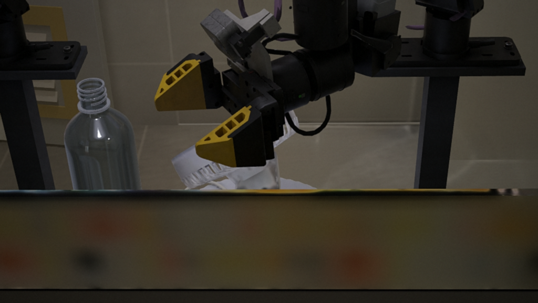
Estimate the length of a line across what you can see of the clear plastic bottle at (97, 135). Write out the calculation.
Real size ~ 6.5 cm
Edges: (64, 140), (133, 131)
Size in the image = sqrt((133 - 64)**2 + (140 - 131)**2) = 70 px
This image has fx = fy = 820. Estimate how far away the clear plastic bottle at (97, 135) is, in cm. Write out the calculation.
Distance = focal length * real size / size in the image = 820 * 6.5 / 70 = 76.1 cm
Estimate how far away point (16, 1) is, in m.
1.086
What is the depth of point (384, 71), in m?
1.120
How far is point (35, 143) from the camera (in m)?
1.225
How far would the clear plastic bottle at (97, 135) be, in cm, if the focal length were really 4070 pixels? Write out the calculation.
Distance = focal length * real size / size in the image = 4070 * 6.5 / 70 = 377.9 cm
